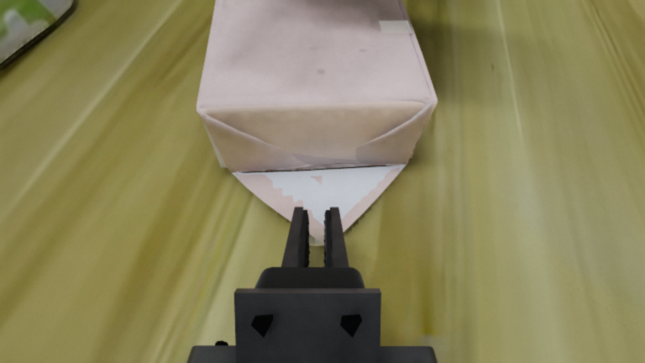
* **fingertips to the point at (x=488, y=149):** 4.7 in to the right, 0.1 in up, 3.4 in forward
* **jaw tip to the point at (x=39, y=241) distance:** 6.4 in
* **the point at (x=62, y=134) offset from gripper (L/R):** 7.1 in to the left
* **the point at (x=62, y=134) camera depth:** 9.5 in
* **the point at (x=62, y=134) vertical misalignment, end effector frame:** 0.4 in up
